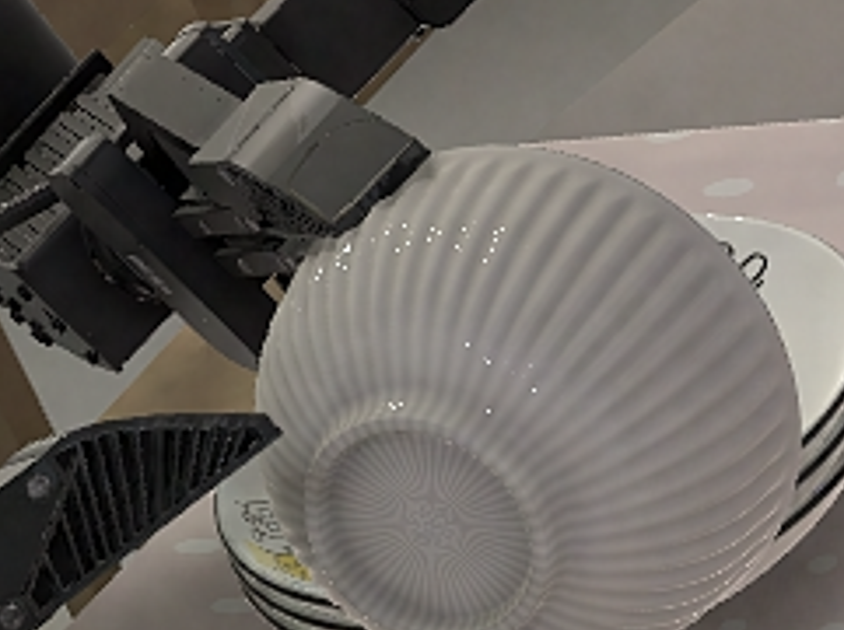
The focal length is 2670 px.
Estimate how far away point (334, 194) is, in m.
0.564
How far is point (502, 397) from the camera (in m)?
0.528
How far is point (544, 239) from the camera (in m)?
0.533
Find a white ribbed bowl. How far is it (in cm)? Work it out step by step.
Position in the image: (604, 463)
Endpoints: (308, 573), (735, 262)
Apparent size = √((735 − 308)² + (573 − 262)²) = 528 px
True size ≈ 10.8 cm
Depth = focal length × true size ÷ apparent size = 2670 × 10.8 ÷ 528 = 54.6 cm
